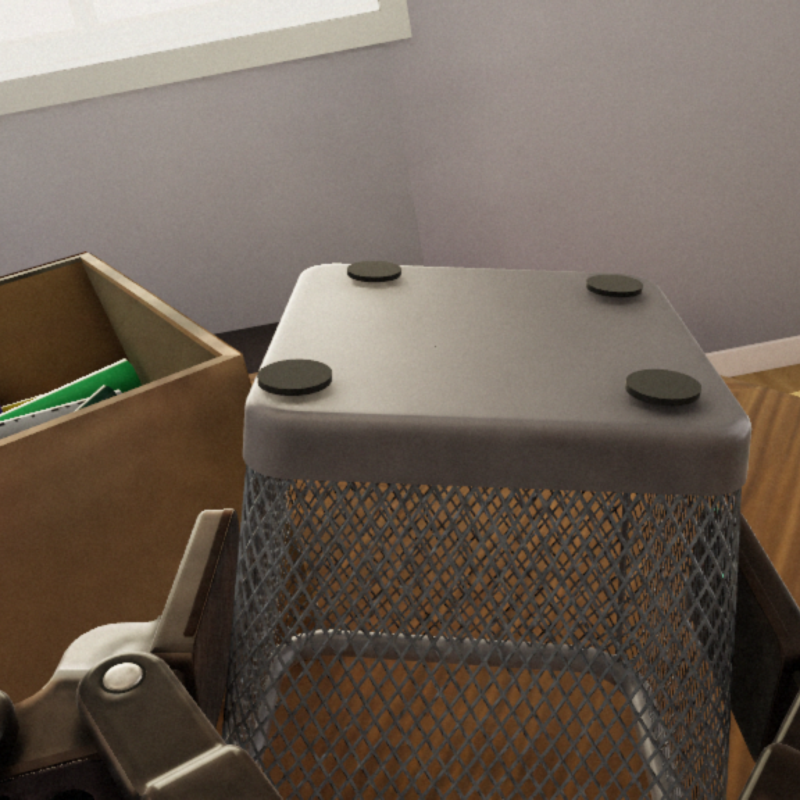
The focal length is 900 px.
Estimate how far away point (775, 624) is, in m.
0.127
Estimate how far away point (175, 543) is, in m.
0.261
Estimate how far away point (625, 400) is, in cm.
12.3
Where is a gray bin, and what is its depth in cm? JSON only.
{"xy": [525, 382], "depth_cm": 12.8}
